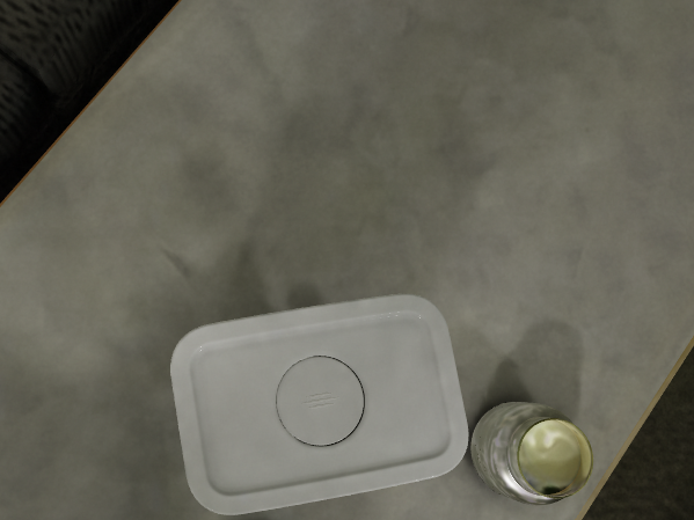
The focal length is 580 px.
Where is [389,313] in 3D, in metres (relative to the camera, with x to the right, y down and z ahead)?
(0.021, 0.033, 0.339)

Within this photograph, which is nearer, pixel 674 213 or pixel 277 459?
pixel 277 459

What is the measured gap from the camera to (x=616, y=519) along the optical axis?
0.98 metres

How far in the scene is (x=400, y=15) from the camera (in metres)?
0.57

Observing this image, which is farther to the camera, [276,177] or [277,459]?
[276,177]

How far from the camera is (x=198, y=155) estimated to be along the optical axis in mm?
500

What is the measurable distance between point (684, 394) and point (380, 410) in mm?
918

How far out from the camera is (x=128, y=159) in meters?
0.48

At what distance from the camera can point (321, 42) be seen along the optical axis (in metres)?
0.55

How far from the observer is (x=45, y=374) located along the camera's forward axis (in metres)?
0.43

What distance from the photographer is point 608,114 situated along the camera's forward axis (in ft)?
1.96

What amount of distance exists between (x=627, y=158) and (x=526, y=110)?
0.10 metres

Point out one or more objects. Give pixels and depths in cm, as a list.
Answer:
- candle jar (509, 459): 45.2 cm

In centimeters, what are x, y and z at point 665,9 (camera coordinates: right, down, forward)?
(29.1, -23.1, 63.4)

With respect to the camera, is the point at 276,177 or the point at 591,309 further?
the point at 591,309

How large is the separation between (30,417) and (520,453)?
15.25 inches

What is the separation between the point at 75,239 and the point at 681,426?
1.02 m

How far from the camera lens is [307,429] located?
12.45 inches
